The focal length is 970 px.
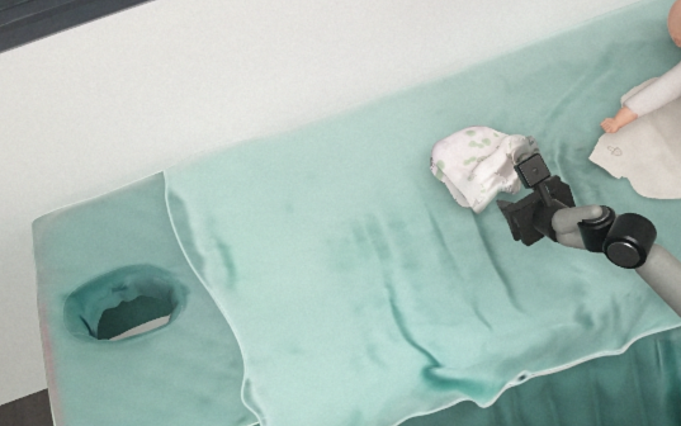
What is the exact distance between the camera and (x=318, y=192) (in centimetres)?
178.4

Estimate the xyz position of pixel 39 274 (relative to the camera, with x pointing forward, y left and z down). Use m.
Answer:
(1.805, 0.556, 0.114)

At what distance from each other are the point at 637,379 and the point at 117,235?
3.212 ft

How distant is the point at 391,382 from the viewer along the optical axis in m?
1.572

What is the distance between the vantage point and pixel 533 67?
6.136ft

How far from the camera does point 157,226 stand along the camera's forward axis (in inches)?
71.28

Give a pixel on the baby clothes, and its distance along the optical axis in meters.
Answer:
(481, 178), 1.669 meters

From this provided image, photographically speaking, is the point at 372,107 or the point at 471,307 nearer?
the point at 471,307

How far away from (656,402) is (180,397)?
82.9 centimetres

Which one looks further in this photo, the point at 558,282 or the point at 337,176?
the point at 337,176

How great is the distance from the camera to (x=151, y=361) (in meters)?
1.649

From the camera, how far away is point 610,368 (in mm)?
1666

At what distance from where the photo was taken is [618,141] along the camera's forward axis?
172.2 centimetres

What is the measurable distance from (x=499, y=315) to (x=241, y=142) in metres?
0.629

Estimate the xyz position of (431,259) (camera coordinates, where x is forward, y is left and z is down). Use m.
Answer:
(1.661, -0.157, 0.079)

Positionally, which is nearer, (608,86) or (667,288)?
(667,288)

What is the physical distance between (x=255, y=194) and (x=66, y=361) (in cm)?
44.7

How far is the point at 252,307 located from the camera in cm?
166.8
